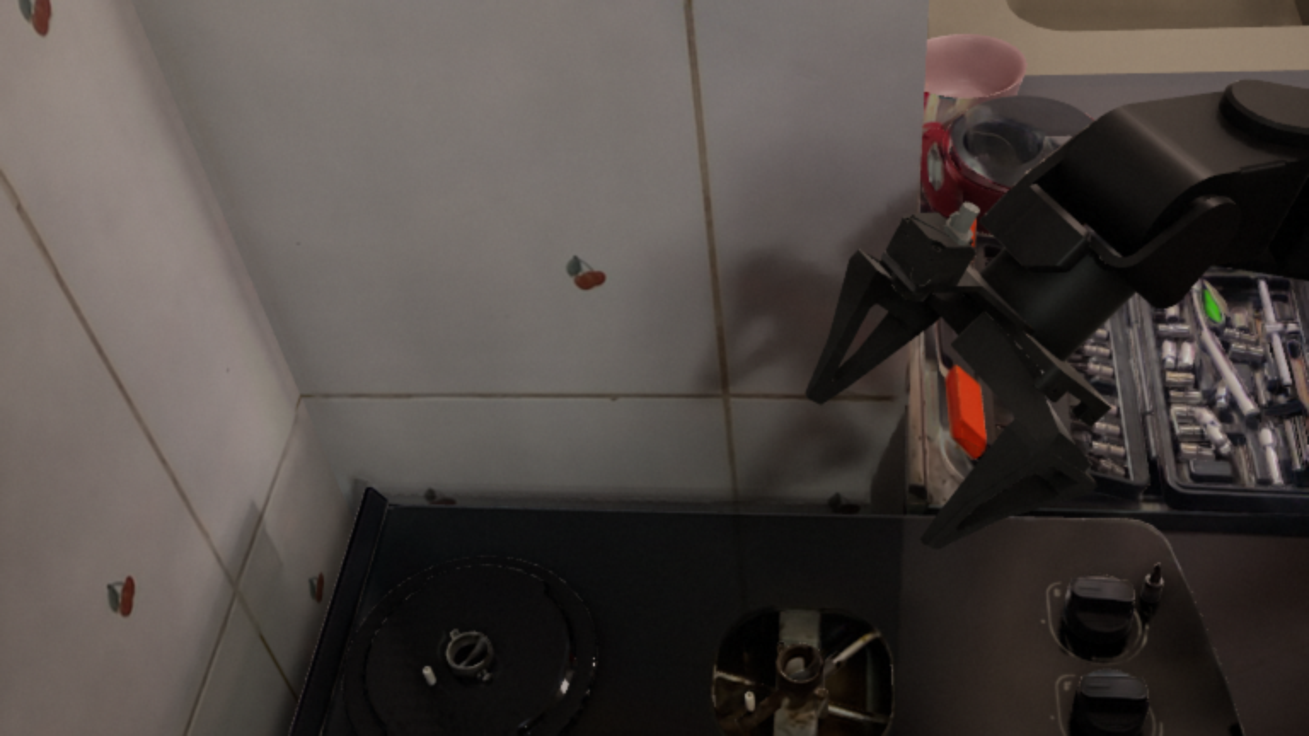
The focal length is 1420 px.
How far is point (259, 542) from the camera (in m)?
1.03
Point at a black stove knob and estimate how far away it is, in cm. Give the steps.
Pixel: (1095, 600)
Opposite edges: (1063, 609), (1134, 609)
Span in pixels = 1134 - 1063 = 71 px
True span ≈ 4.2 cm
Distance = focal length · true span / span in pixels = 1420 · 4.2 / 71 = 84.0 cm
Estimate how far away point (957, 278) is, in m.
0.59
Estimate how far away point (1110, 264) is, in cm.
61.0
